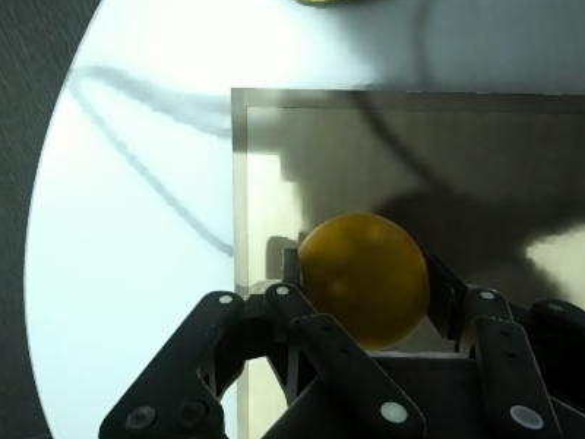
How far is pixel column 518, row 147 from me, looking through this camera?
Around 18.8 centimeters
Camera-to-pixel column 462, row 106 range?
Around 18.2 centimeters
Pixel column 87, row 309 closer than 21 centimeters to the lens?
No
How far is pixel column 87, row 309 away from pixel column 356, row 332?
Around 24.0 centimeters
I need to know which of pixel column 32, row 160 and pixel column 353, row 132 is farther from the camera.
Pixel column 32, row 160
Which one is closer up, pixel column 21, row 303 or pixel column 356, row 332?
Pixel column 356, row 332
